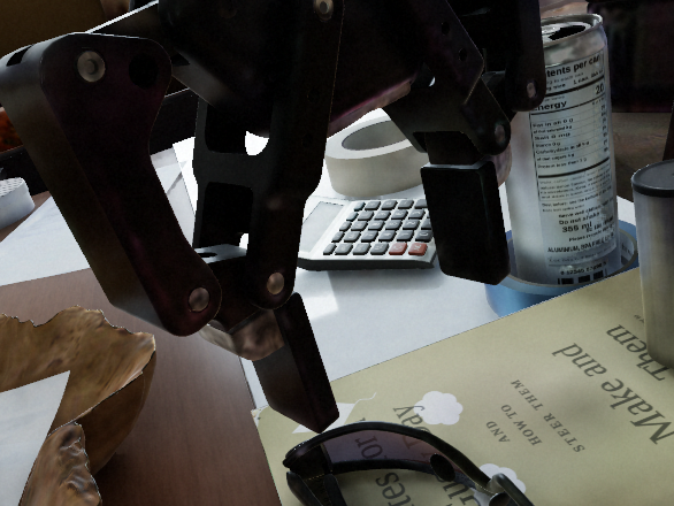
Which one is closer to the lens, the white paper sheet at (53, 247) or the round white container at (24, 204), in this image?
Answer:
The white paper sheet is closer.
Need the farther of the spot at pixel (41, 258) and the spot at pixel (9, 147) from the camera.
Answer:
the spot at pixel (9, 147)
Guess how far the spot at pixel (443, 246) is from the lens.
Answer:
Maybe 211 millimetres.
